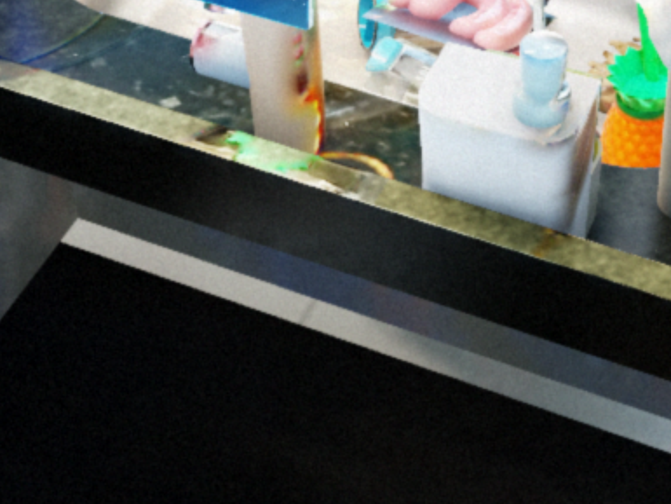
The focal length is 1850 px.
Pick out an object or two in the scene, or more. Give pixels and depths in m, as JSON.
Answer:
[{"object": "grey soap dispenser", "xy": [462, 145], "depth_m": 1.146}]

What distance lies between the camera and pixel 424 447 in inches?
83.42

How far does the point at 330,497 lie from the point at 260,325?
270 millimetres

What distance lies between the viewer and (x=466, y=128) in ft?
3.709

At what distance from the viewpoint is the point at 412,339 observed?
2357 millimetres

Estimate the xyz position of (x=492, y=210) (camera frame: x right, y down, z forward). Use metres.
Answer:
(0.100, -0.027, 1.185)

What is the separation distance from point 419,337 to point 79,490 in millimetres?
505

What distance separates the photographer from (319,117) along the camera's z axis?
4.271 ft

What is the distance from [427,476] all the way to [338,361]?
19.8cm

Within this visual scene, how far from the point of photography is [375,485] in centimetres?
208.5

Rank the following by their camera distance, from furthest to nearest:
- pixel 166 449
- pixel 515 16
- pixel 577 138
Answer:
1. pixel 166 449
2. pixel 515 16
3. pixel 577 138

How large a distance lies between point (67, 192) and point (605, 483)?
0.769 m

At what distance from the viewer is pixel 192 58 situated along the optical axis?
4.239ft

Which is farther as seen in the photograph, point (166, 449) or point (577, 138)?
point (166, 449)

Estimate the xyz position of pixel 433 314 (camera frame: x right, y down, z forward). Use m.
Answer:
(0.116, 0.075, 2.193)

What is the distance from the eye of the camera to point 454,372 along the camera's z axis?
2318 mm

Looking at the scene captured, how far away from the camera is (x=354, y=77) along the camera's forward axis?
1596 millimetres
